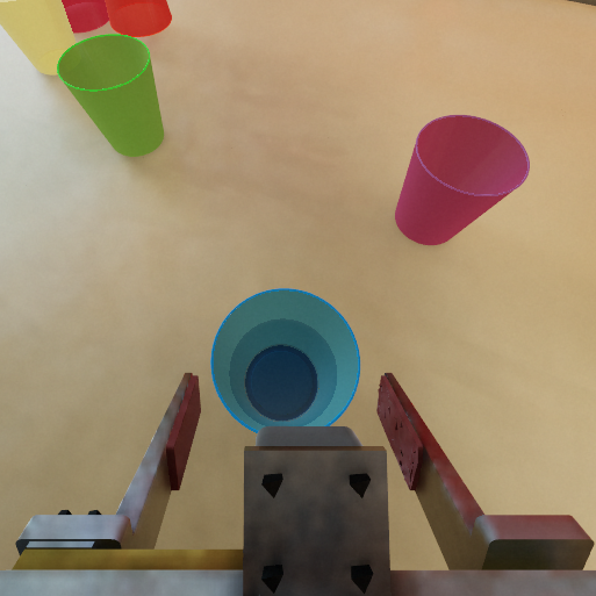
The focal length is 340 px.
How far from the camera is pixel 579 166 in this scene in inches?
13.84

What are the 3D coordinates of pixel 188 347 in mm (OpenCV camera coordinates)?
(-84, 37, 255)

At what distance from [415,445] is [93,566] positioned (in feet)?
0.338

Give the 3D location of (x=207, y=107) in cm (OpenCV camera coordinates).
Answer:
(-10.2, -21.3, 35.4)

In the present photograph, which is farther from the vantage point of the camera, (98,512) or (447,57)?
(447,57)

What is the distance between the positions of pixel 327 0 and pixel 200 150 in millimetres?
323

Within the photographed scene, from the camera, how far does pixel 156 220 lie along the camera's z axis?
0.295m

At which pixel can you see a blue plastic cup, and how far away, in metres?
(275, 342), 0.217 metres

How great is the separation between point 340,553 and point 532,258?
31.8 centimetres

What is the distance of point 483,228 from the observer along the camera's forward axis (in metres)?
0.315

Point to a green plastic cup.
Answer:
[121,102]

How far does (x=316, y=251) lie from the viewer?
294 mm

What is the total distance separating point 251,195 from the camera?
0.312 m

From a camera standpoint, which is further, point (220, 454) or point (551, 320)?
point (551, 320)

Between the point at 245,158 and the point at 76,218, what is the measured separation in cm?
17.0

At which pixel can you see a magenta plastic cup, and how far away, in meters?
[449, 166], 0.292 meters

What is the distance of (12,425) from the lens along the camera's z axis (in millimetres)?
225

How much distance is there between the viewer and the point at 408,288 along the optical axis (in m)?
0.287

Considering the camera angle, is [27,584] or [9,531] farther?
[9,531]

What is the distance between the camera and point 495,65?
0.409 metres

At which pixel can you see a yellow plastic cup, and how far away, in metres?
[34, 8], 0.295 metres
